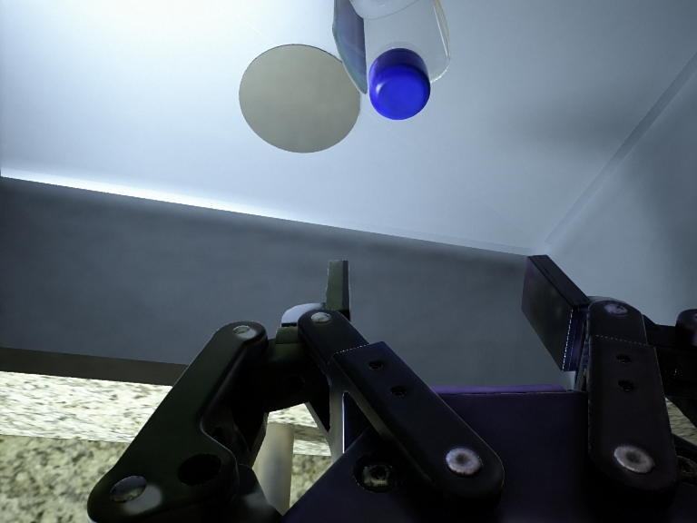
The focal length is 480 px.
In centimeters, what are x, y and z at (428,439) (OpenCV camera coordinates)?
(1.3, 2.8, 7.7)

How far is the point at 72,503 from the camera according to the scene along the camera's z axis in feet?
1.517

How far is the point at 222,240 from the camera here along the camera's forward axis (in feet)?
1.700

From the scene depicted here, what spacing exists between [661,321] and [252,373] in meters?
0.430

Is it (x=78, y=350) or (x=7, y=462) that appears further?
(x=7, y=462)

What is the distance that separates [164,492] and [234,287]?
1.386ft

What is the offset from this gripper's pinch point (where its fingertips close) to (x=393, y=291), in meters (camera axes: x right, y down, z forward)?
(0.019, 0.026, 0.355)

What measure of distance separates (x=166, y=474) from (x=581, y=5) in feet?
1.431

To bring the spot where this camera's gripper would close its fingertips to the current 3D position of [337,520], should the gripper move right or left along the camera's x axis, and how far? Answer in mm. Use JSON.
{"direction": "left", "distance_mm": 32}

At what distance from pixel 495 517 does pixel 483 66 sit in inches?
16.22

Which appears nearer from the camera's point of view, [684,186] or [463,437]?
[463,437]

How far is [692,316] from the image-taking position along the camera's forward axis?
11.7 centimetres

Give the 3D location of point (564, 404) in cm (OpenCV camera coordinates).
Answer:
(4.2, 2.8, 9.4)

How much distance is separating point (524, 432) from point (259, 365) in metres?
0.059

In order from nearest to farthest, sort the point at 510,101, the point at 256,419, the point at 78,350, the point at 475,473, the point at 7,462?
the point at 475,473, the point at 256,419, the point at 78,350, the point at 510,101, the point at 7,462

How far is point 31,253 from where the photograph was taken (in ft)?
1.499

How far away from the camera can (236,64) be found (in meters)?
0.412

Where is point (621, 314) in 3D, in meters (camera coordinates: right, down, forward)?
(0.068, 0.013, 0.120)

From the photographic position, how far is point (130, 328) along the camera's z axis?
0.433 metres

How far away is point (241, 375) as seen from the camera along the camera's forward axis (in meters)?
0.113

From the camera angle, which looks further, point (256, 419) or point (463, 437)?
point (256, 419)

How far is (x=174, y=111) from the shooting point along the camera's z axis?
1.465 feet

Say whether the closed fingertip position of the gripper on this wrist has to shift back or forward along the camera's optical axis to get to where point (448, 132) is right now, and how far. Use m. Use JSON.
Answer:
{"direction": "forward", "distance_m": 0.294}

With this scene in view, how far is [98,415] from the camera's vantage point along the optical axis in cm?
45.2

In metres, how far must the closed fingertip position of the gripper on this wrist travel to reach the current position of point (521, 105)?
0.337

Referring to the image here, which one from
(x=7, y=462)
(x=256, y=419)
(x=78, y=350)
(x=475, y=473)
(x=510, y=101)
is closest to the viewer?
(x=475, y=473)

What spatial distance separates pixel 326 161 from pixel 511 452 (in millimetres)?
435
